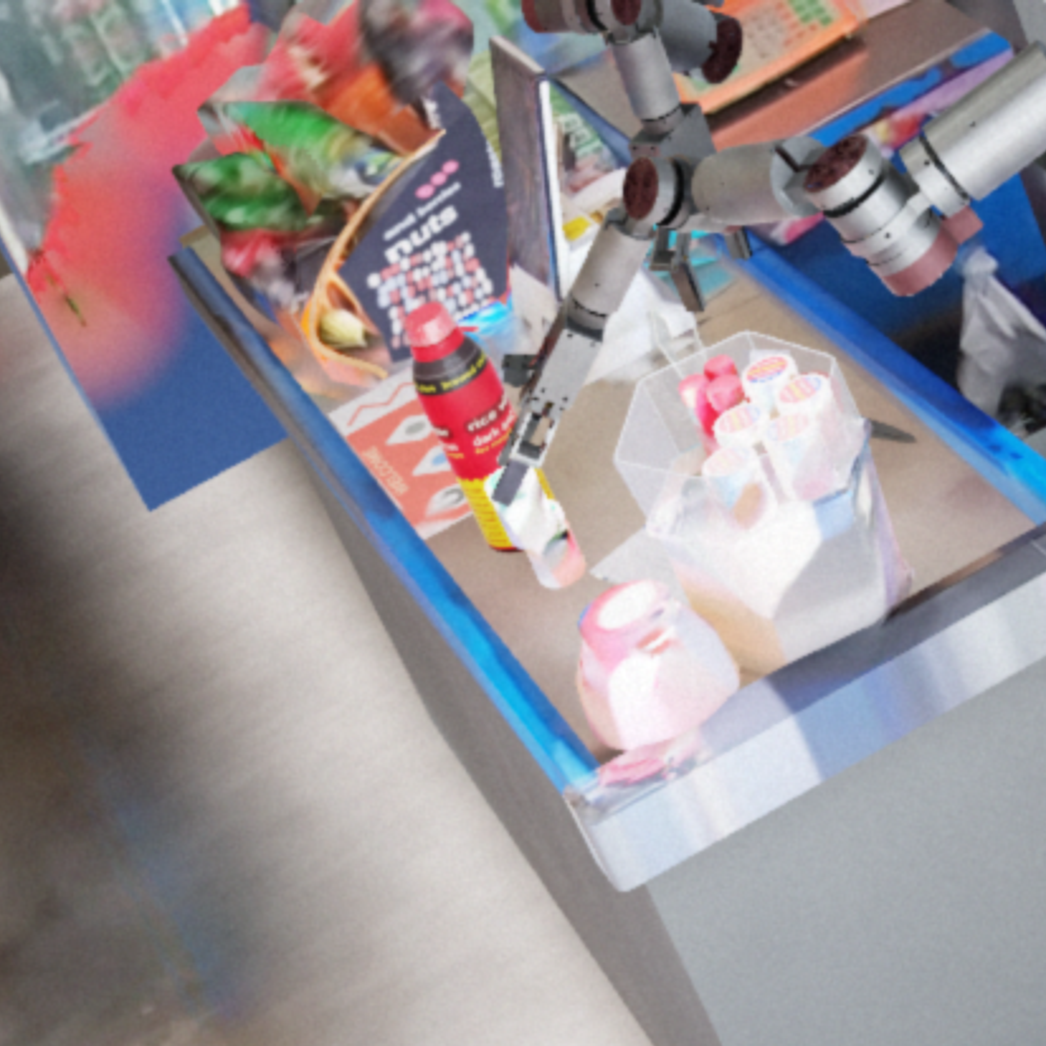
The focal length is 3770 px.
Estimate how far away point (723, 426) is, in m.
3.423
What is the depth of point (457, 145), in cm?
436.1
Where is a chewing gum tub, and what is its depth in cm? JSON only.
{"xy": [530, 525], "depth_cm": 369.8}
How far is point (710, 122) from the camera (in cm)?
461.2
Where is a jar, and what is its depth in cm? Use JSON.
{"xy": [687, 680], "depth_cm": 347.3}
